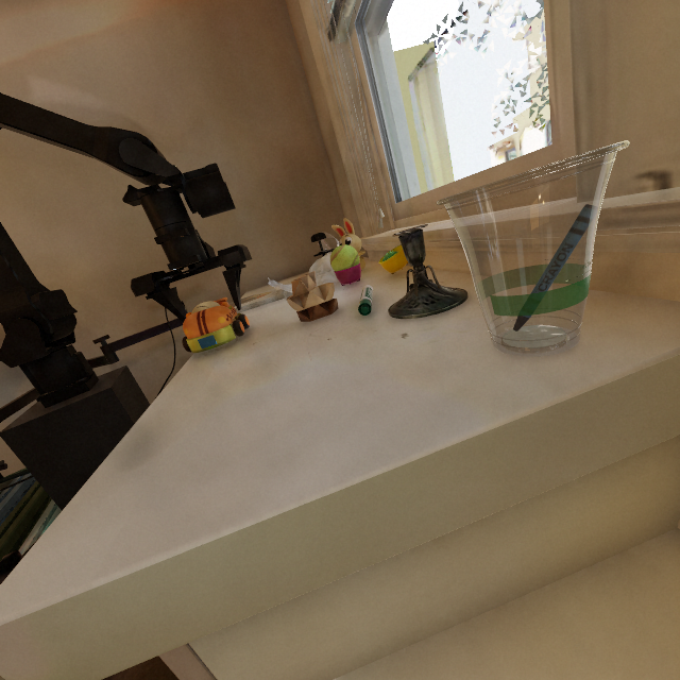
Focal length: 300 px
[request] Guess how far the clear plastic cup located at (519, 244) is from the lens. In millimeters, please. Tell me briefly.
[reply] About 166 mm from the camera.
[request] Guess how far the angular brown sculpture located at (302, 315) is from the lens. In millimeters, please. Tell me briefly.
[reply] About 455 mm from the camera.
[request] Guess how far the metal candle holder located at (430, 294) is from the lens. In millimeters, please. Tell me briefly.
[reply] About 343 mm from the camera.
